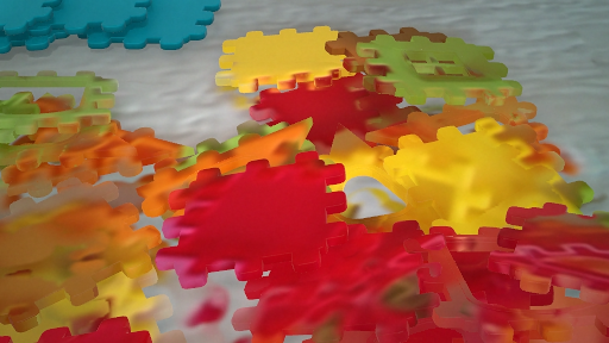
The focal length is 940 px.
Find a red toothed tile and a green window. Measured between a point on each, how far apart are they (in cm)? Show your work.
Red toothed tile: at (286, 220), depth: about 25.9 cm
Green window: at (478, 81), depth: about 33.1 cm
Gap across the image: about 8.1 cm
Depth gap = 33.1 - 25.9 = 7.2 cm
Straight-line distance = sqrt(gap across the image^2 + depth gap^2) = sqrt(8.1^2 + 7.2^2) = 10.8 cm
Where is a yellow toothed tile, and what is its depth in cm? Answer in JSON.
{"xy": [300, 50], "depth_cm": 36.8}
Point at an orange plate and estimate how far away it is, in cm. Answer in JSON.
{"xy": [81, 249], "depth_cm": 26.7}
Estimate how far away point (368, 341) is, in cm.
21.8
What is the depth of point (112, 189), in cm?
29.2
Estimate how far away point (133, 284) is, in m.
0.260
